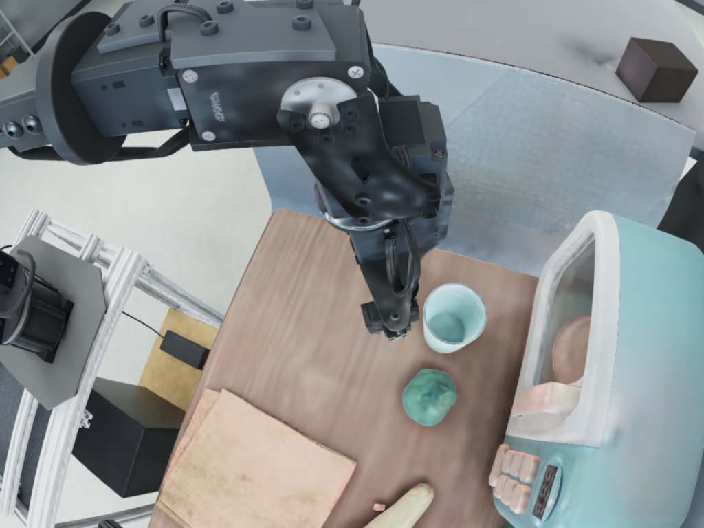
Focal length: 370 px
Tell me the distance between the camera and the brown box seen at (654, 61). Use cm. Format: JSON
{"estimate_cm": 32.2}
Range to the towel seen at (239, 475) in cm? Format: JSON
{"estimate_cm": 29.2}
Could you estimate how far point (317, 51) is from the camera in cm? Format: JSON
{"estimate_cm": 7.1}
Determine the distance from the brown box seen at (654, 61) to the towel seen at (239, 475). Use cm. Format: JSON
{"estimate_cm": 70.3}
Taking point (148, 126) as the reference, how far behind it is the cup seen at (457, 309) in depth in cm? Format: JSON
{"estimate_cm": 22.5}
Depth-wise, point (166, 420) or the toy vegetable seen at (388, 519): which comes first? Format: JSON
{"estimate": "toy vegetable seen at (388, 519)"}
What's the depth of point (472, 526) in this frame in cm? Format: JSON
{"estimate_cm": 25.6}
